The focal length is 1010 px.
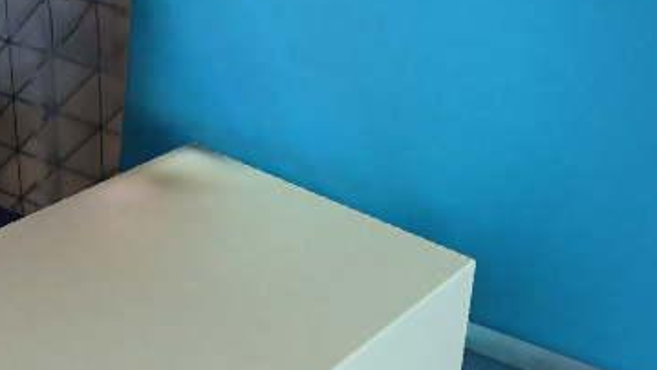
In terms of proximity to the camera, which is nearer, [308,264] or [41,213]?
[308,264]

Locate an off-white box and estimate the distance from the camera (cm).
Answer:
(280, 332), 58.0 cm

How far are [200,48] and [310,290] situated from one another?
11.79 inches

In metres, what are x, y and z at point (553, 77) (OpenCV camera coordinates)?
(0.154, -0.073, 0.698)

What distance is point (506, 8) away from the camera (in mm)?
705

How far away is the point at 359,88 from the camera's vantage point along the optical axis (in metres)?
0.78

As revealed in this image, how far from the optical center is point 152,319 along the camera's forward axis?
0.59 meters

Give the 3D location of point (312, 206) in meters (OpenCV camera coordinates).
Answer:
(-0.012, 0.015, 0.712)

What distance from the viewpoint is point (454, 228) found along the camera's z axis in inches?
29.89

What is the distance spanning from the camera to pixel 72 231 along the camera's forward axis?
2.192ft

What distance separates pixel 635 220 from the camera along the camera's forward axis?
2.262 ft

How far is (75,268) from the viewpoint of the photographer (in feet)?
2.07

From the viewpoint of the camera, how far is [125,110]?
0.90 m

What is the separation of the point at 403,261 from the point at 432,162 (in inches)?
4.97

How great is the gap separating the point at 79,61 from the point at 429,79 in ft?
3.76

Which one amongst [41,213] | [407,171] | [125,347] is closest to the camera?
[125,347]

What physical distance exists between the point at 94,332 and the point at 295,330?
114 mm
